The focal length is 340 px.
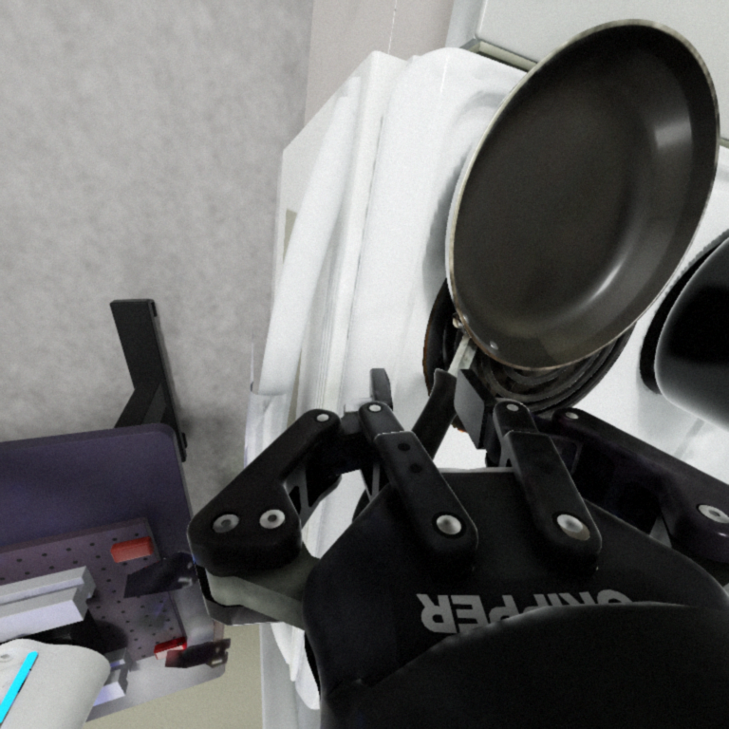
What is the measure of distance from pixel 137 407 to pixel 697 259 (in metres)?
1.114

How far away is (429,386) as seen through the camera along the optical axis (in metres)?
0.303

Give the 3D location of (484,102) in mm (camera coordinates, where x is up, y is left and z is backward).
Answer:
(162, -74, -212)

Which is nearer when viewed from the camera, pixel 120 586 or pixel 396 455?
pixel 396 455

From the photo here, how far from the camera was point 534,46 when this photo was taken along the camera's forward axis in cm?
20.9

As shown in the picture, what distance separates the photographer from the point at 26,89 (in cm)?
77.0

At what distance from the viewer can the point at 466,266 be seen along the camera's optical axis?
248 mm

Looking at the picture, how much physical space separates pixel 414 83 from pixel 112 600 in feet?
2.333

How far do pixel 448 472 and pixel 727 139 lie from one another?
1.300 feet

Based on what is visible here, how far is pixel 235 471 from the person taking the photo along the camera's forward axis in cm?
138.6

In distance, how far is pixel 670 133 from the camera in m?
0.232

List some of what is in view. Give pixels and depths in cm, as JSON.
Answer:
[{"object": "frying pan", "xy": [616, 196], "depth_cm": 25.9}]

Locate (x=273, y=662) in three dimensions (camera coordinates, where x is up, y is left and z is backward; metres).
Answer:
(-0.909, 0.277, -1.047)

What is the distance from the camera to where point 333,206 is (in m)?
0.268

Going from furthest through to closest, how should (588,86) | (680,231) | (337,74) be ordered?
(337,74) → (680,231) → (588,86)

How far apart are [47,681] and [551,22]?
0.780 metres

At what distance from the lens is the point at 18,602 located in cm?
41.6
